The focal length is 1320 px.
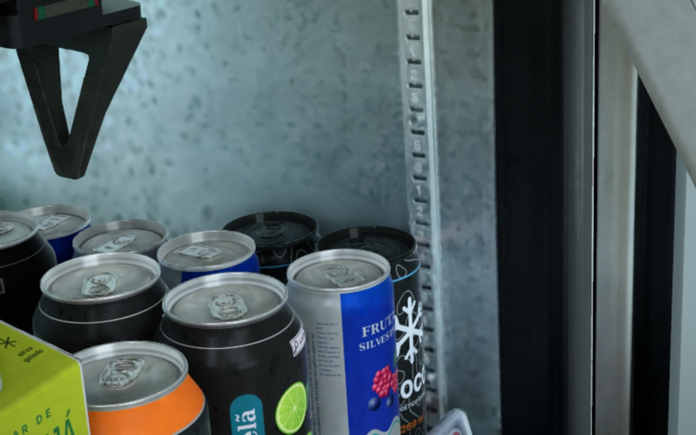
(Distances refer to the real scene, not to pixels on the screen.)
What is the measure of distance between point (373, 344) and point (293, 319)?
8.1 centimetres

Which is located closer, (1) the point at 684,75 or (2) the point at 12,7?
(1) the point at 684,75

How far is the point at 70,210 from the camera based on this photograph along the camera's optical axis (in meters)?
0.752

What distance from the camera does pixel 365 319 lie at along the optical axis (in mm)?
628

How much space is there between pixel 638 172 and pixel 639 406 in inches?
5.12

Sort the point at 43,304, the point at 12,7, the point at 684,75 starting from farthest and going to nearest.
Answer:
1. the point at 43,304
2. the point at 12,7
3. the point at 684,75

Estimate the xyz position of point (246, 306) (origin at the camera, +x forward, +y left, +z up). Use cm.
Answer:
(56.0, 4.3, -3.8)

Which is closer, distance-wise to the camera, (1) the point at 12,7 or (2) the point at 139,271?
(1) the point at 12,7

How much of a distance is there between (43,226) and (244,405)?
0.234m

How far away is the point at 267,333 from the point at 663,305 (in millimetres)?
231

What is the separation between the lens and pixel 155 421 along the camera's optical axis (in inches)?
19.15

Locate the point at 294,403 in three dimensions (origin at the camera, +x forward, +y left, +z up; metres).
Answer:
(0.563, 0.023, -0.080)

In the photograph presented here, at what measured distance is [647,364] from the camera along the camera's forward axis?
2.241 ft

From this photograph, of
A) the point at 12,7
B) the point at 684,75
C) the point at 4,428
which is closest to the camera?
the point at 684,75

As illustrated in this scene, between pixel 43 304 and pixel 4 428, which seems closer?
pixel 4 428

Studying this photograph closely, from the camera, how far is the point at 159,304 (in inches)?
23.19

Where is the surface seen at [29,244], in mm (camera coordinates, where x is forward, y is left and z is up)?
(652, 158, -13)

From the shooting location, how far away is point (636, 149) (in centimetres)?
64.5

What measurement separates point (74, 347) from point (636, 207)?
11.15 inches

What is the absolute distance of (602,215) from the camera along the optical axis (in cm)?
66.6

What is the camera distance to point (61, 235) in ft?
2.335

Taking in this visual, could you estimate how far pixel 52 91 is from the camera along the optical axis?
1.924 ft

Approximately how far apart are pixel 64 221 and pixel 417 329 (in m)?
0.208
